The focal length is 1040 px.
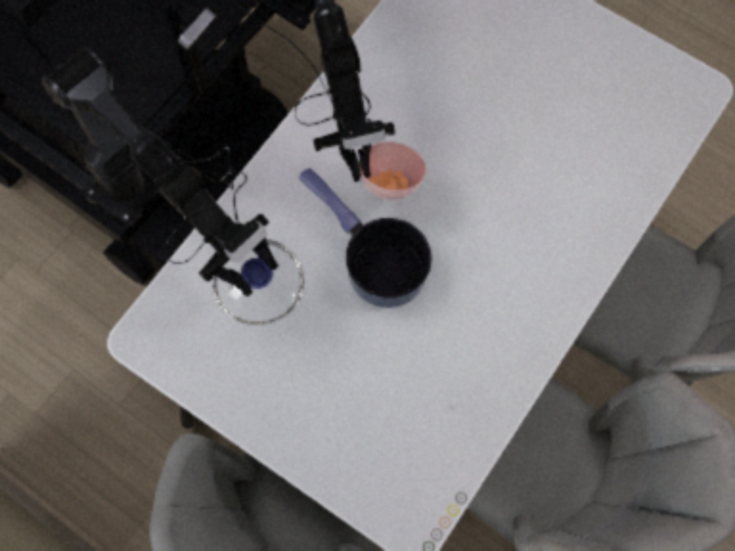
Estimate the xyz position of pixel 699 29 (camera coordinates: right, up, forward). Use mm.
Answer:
(1022, 757, 3187)

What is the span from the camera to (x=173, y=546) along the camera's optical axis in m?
1.769

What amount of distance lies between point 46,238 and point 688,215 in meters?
1.820

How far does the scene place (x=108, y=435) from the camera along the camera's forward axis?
8.942 ft

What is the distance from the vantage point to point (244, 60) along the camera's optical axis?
270.1 centimetres

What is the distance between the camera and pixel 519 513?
86.71 inches

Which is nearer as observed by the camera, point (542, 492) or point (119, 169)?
point (119, 169)

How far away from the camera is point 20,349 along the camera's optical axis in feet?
9.204

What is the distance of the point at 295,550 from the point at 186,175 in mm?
871

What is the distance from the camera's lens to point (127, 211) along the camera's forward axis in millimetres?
2126

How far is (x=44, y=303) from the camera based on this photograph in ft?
9.357

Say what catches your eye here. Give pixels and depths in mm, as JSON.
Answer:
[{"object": "dark blue pot", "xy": [376, 257], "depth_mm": 2096}, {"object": "pink bowl", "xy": [408, 167], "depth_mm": 2055}]

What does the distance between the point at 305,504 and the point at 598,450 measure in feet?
2.112

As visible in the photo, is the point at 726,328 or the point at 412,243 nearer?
the point at 412,243

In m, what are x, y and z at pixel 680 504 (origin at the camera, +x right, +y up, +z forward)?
(0.576, -0.421, 1.908)

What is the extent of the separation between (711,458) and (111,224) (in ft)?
5.160

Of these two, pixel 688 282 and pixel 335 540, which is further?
pixel 688 282

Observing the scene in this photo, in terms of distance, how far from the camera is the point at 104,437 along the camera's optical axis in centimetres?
272.4
